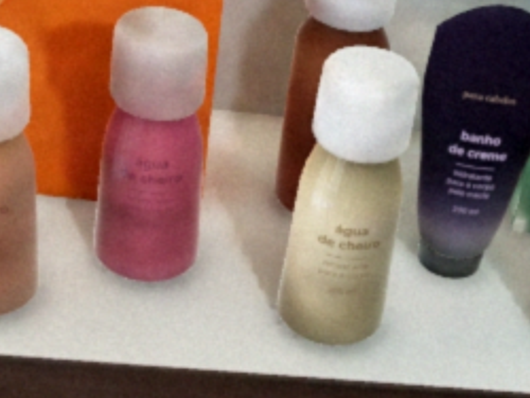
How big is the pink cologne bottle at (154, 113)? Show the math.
Real span ≈ 16.6 cm
Opposite edges: (143, 281), (162, 6)
Apparent span = √((162 - 143)² + (281 - 6)²) = 276 px
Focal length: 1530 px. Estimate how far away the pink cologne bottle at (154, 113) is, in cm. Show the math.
Depth = focal length × real span / apparent span = 1530 × 16.6 / 276 = 92.0 cm
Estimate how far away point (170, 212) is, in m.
0.907
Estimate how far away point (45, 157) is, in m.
0.976
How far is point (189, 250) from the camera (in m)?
0.939
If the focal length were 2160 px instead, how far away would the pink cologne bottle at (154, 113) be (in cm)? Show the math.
Depth = focal length × real span / apparent span = 2160 × 16.6 / 276 = 129.9 cm
